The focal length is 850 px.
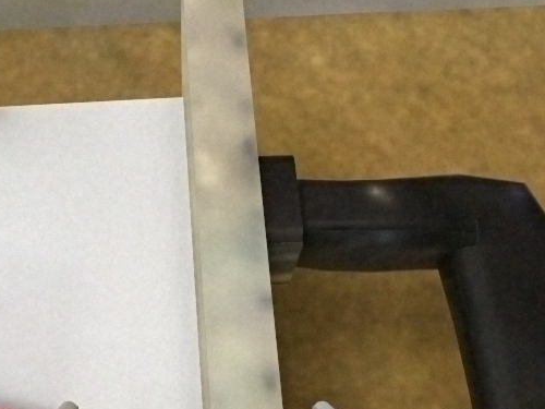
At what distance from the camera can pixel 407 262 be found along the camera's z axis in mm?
244

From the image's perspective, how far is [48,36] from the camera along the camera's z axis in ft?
1.379

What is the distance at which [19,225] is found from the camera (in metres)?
0.274

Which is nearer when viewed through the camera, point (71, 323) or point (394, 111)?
point (71, 323)

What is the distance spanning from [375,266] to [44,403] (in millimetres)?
108

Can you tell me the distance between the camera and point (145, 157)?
28.8 centimetres

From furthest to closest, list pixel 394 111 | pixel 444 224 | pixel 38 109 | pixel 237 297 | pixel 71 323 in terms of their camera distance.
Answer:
1. pixel 394 111
2. pixel 38 109
3. pixel 71 323
4. pixel 444 224
5. pixel 237 297

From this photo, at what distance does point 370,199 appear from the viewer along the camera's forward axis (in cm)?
23.0

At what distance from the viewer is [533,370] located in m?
0.225

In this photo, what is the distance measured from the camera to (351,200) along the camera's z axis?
0.229 m

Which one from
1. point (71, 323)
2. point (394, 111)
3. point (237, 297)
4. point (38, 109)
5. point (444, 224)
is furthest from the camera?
point (394, 111)

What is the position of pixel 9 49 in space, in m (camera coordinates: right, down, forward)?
(-0.133, -0.079, 0.416)

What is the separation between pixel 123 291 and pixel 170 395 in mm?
36

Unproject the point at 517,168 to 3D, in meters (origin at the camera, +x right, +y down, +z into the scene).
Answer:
(0.113, -0.017, 0.415)

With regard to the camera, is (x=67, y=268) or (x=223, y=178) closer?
(x=223, y=178)

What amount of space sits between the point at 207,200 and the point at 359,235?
0.138 ft

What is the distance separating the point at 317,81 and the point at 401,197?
7.93 inches

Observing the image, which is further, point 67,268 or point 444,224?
point 67,268

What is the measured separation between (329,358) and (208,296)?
17.9 cm

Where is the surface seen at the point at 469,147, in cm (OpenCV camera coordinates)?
(9.2, -2.7, 41.6)

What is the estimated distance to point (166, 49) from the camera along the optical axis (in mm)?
423

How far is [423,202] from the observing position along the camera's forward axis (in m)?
0.231

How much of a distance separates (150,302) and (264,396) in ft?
0.262
